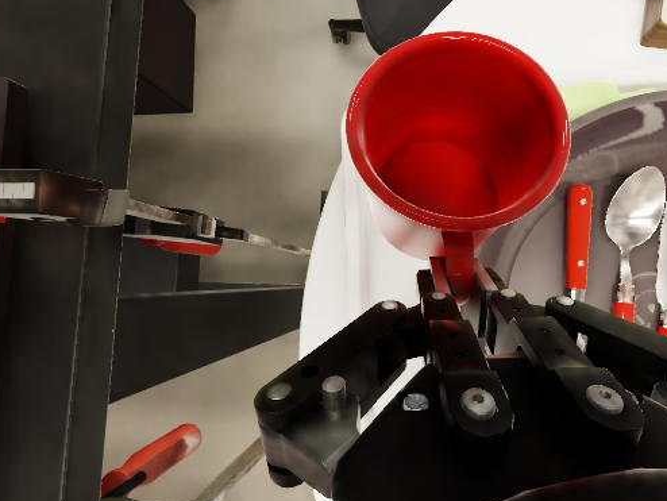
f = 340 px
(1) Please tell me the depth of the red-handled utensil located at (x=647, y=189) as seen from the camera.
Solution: 229 millimetres
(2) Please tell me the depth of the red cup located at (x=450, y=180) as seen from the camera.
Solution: 207 millimetres
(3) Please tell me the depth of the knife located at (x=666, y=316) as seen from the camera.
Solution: 225 millimetres
